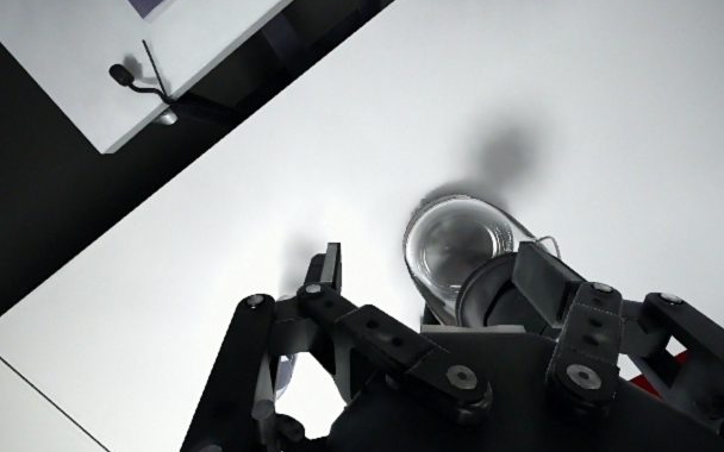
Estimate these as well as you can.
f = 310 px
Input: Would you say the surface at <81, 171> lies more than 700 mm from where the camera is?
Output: yes
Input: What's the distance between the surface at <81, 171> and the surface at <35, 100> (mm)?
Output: 276
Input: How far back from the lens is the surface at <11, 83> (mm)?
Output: 1120
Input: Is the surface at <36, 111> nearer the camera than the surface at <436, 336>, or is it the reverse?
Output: surface at <436, 336>
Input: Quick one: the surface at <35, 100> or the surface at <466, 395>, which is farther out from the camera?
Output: surface at <35, 100>
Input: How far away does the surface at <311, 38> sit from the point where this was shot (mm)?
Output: 1092
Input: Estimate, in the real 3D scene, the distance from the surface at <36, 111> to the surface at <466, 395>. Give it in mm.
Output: 1674
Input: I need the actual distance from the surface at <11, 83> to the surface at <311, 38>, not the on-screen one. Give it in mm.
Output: 1078
